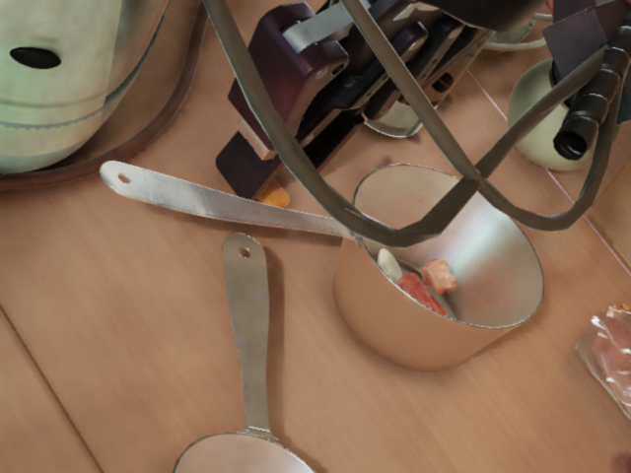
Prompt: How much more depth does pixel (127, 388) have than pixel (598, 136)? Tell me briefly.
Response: Just about 0.088 meters.

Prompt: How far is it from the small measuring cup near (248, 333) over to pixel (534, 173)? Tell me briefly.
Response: It comes to 0.247 meters.

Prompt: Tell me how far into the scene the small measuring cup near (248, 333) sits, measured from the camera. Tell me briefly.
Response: Around 0.667 meters.

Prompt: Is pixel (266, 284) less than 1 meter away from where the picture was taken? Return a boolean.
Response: true

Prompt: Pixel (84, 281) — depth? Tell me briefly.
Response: About 0.691 meters.

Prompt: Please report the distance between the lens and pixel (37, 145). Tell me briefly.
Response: 0.686 meters.

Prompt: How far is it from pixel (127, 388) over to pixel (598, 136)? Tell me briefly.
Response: That's roughly 0.192 meters.

